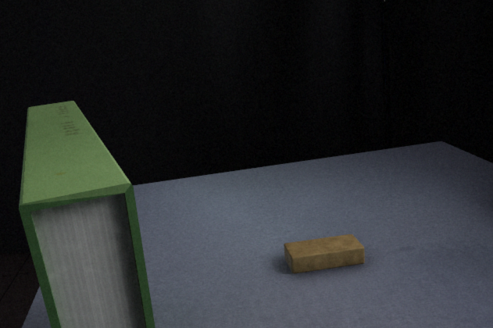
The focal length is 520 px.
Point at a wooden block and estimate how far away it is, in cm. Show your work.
Location: (301, 255)
Edges: (285, 259), (364, 247)
Size in pixels = √((364 − 285)² + (259 − 247)²) = 80 px
True size ≈ 6.4 cm
Distance from the camera = focal length × true size / size in pixels = 520 × 6.4 / 80 = 41.6 cm
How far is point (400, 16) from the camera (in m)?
1.82
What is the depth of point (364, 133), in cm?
198.1
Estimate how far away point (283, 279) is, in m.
0.41
